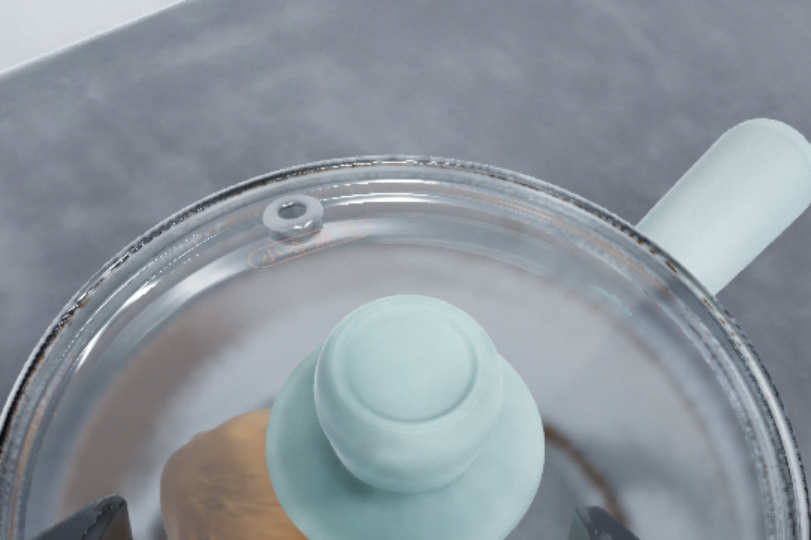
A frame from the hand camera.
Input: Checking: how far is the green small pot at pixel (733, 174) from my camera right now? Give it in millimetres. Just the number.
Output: 254
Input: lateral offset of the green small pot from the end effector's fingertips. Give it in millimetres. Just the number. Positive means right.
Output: 96
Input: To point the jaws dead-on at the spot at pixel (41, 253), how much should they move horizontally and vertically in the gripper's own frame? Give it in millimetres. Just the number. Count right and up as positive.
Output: (-138, -46)
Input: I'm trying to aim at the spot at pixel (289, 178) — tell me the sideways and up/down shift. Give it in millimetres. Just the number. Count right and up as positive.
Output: (-18, 21)
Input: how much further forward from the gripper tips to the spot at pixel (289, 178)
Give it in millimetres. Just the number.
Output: 110
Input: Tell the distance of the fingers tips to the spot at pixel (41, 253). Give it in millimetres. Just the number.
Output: 300
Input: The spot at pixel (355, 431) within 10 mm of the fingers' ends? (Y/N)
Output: N
